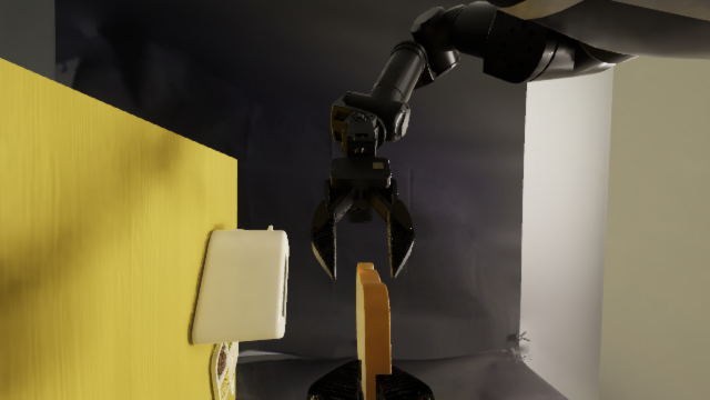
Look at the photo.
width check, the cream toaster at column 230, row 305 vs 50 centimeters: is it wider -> no
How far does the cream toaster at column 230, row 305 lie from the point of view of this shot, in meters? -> 0.500 meters
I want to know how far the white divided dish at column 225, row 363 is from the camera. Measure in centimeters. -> 64.1 centimeters
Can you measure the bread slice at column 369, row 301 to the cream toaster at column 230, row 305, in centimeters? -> 44.9 centimeters
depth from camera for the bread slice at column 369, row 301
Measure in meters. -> 0.155 meters
